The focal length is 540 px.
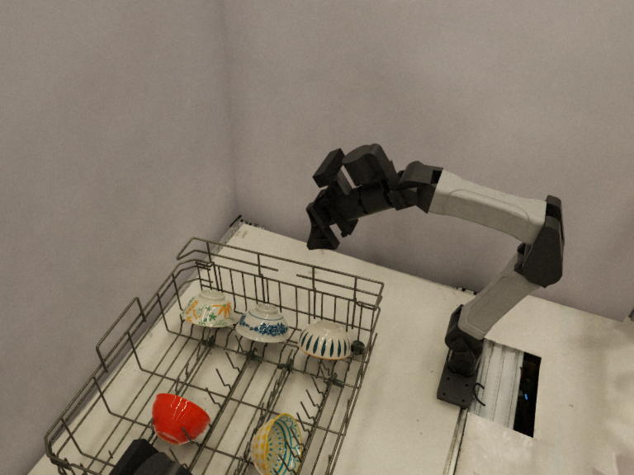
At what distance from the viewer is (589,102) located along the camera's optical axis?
1040 mm

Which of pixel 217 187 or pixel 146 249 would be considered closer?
pixel 146 249

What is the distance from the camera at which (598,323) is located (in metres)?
1.31

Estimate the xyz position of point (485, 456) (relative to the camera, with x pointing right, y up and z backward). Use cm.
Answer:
(32.7, -42.4, -104.9)

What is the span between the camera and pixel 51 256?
93.0cm

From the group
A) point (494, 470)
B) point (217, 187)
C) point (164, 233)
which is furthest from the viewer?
point (217, 187)

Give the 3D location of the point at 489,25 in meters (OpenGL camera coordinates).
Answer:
(0.326, 0.403, -1.027)

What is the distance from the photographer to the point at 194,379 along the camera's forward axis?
116.4 centimetres

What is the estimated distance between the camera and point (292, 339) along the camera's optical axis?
4.111 ft

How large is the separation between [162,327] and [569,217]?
0.96m

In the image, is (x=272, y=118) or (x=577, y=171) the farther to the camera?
(x=272, y=118)

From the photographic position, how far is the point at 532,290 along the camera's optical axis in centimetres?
95.6

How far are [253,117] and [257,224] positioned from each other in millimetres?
331

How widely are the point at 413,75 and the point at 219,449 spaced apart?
0.86 metres

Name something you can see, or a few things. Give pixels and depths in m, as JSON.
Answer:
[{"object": "red bowl", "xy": [194, 422], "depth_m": 0.966}, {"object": "grey wire dish rack", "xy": [356, 345], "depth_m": 1.185}, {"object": "white bowl", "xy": [272, 326], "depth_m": 1.131}]

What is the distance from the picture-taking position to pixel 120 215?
1080 millimetres

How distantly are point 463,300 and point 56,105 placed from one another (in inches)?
39.33

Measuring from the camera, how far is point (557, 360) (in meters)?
1.22
